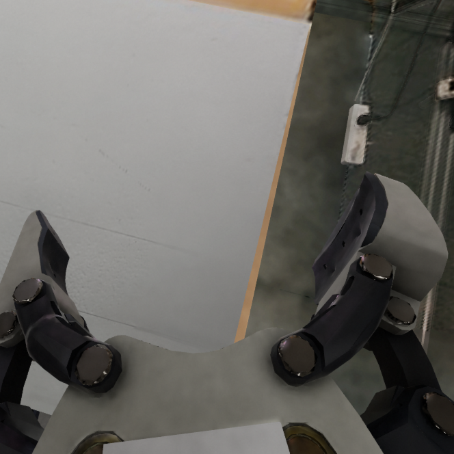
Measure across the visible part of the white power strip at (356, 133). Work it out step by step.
Actual size ≈ 21.3 cm
Endpoints: (351, 165), (362, 104)
Size in the image = √((362 − 351)² + (165 − 104)²) = 62 px
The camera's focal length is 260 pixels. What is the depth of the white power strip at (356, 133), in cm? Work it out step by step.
Depth = focal length × actual size ÷ size in the image = 260 × 21.3 ÷ 62 = 89.3 cm
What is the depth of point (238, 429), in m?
0.05
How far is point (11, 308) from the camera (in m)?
0.08
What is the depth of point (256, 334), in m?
0.07
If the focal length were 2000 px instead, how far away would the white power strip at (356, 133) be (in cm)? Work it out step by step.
Depth = focal length × actual size ÷ size in the image = 2000 × 21.3 ÷ 62 = 687.1 cm
